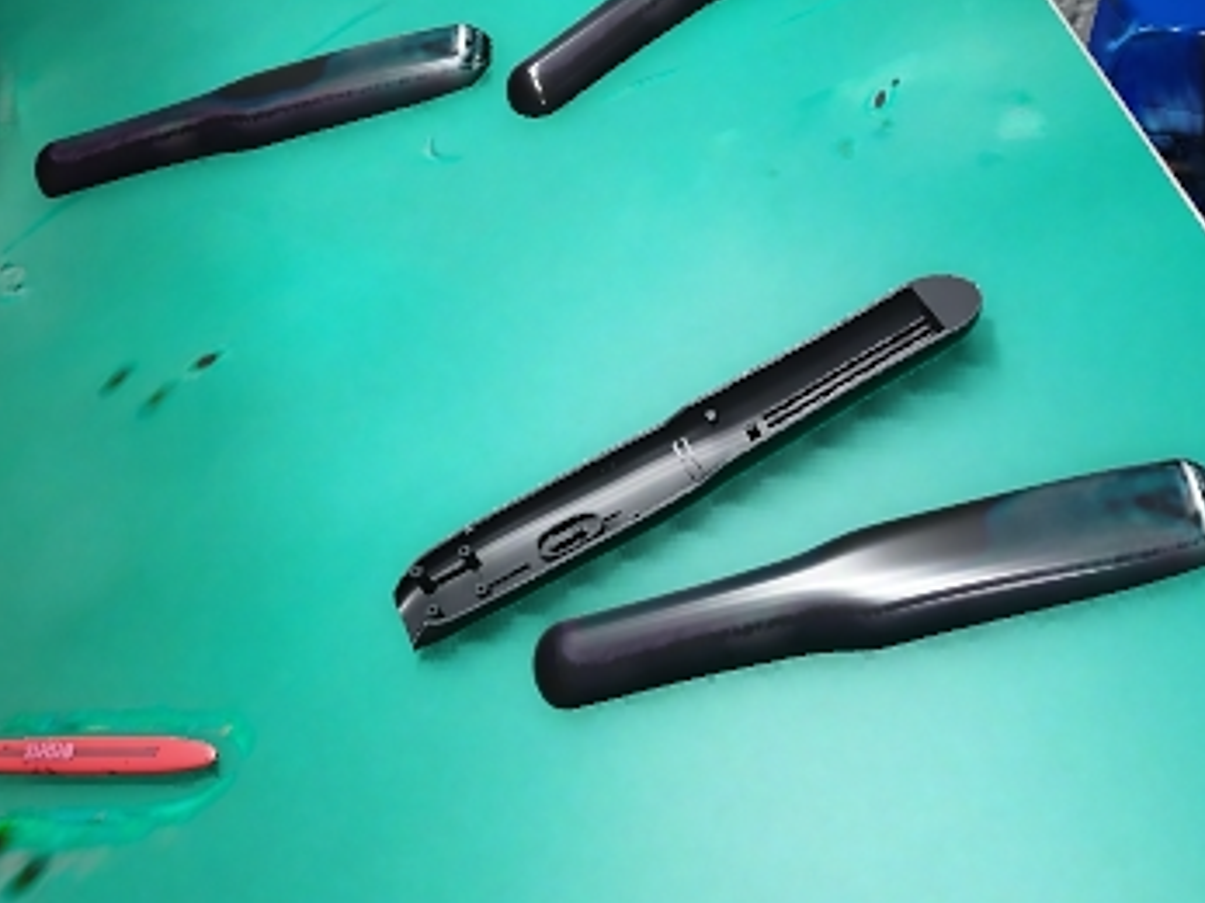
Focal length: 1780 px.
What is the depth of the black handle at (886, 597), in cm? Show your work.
Actual span ≈ 4.2 cm
Opposite edges: (869, 524), (898, 645)
Apparent span = sqrt((898 - 869)^2 + (645 - 524)^2) = 124 px
Distance from the camera = focal length * actual span / apparent span = 1780 * 4.2 / 124 = 60.3 cm
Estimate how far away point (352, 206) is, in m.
0.79
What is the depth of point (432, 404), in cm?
69.7
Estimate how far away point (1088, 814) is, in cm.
51.6
